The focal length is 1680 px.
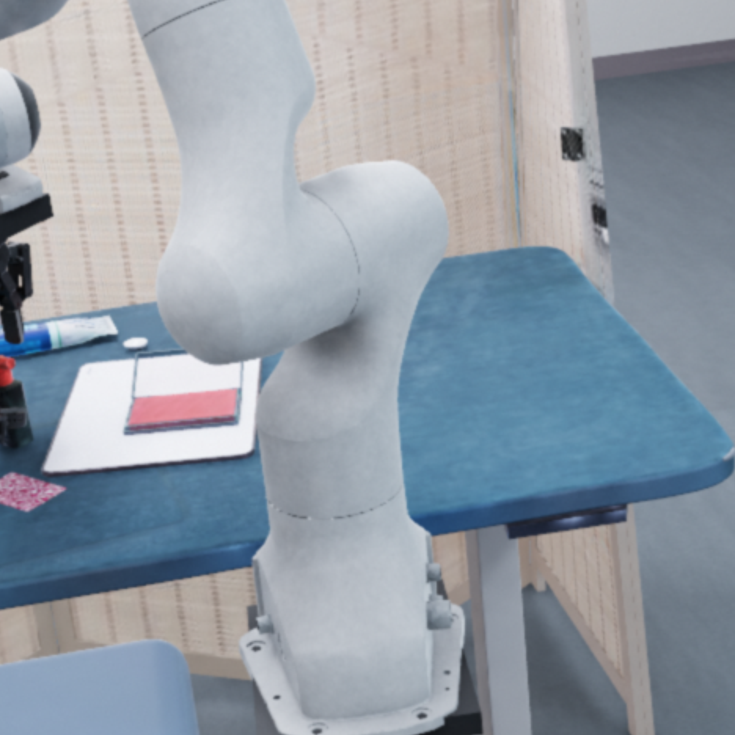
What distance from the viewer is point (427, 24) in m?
2.445

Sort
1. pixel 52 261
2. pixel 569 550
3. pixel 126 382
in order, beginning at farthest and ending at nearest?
pixel 569 550 > pixel 52 261 > pixel 126 382

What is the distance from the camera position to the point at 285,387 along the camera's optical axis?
129.5cm

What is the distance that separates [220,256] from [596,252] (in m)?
1.062

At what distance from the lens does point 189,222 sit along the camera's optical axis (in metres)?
1.201

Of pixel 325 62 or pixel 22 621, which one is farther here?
pixel 22 621

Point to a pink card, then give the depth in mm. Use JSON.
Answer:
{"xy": [29, 497], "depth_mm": 1724}

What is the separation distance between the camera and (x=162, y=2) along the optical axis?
1202mm

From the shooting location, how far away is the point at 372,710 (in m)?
1.273

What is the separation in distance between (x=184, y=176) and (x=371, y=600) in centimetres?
34.9

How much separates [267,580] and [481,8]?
1.393m

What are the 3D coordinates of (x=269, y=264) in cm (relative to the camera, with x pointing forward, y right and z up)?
(118.2, -6.9, 7.2)

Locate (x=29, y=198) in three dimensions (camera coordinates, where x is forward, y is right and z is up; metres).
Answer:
(1.699, -0.341, 0.170)

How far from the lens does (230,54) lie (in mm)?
1199

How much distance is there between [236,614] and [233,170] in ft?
4.942

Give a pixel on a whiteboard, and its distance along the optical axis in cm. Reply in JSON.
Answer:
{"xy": [90, 407], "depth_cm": 190.6}

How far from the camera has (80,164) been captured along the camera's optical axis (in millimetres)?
2399

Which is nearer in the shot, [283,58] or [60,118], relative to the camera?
[283,58]

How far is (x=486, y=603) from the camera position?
2.025 meters

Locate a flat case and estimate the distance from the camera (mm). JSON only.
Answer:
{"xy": [175, 372], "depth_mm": 1938}
